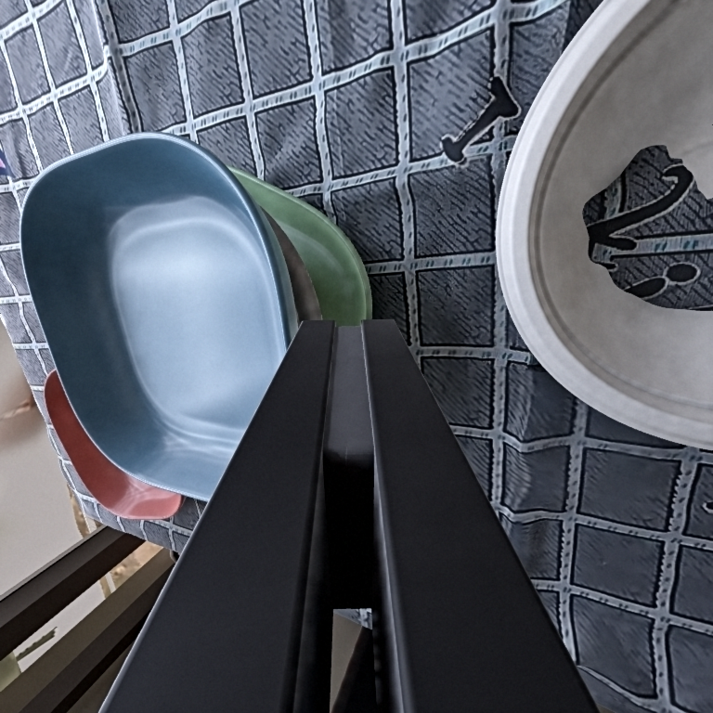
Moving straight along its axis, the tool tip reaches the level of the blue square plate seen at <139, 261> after 0.102 m.
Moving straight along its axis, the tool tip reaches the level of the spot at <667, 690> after 0.009 m.
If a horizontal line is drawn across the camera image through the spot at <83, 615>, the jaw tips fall above it.
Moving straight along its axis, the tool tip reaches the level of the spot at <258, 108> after 0.145 m.
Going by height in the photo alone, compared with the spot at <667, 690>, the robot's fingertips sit higher.
